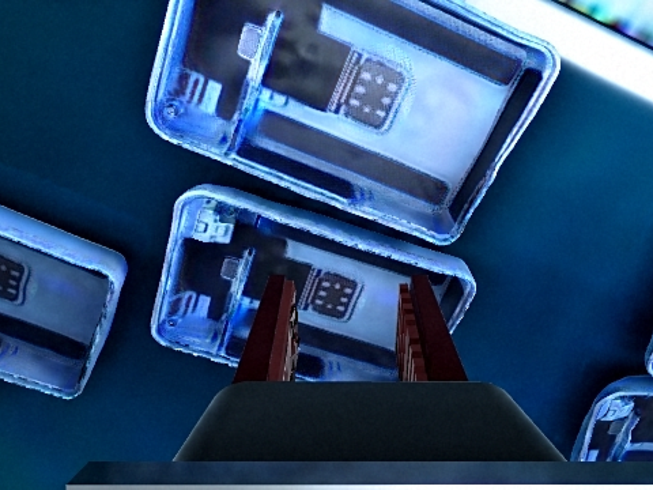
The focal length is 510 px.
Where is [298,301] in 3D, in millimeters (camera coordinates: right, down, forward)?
(-10, 21, 188)

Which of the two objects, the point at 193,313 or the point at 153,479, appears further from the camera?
the point at 193,313

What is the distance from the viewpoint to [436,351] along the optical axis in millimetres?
95

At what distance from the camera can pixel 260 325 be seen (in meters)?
0.10

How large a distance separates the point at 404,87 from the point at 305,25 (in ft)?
0.11

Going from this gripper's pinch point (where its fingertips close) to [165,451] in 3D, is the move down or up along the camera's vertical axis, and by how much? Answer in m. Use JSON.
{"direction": "down", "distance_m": 0.077}

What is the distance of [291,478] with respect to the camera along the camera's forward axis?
0.074 ft

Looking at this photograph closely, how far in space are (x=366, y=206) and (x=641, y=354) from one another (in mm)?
135

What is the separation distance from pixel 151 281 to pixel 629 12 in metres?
0.17

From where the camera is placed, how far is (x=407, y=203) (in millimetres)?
166

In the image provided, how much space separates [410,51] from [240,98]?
0.05m

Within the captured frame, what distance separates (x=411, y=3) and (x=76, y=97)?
104 millimetres

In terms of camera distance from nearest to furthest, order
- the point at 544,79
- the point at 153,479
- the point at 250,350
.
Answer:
1. the point at 153,479
2. the point at 250,350
3. the point at 544,79

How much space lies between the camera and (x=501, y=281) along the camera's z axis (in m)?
0.19

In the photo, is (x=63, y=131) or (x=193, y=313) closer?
(x=63, y=131)

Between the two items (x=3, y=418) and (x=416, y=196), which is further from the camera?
(x=3, y=418)

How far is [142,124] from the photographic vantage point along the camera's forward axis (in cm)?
16.1

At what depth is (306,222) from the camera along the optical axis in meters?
0.16

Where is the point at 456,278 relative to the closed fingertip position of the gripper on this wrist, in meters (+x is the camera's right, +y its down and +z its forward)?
(0.040, -0.005, 0.052)

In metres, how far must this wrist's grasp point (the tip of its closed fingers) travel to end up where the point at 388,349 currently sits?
0.08

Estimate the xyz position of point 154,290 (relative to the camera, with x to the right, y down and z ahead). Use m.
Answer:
(-0.064, 0.017, 0.192)

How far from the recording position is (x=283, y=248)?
17.8 cm

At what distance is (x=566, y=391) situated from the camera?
0.21 m

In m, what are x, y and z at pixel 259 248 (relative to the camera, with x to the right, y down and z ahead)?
(-0.023, 0.001, 0.177)

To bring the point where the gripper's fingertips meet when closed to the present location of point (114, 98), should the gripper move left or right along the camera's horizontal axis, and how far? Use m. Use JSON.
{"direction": "left", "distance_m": 0.070}

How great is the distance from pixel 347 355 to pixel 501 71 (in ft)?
0.38

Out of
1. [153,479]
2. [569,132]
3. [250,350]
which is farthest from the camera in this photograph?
[569,132]
